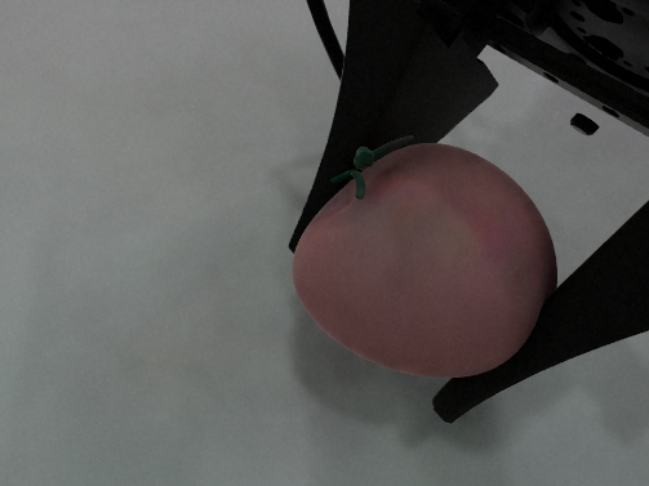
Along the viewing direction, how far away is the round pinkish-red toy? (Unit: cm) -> 8.4
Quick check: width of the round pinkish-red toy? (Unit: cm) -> 5.3
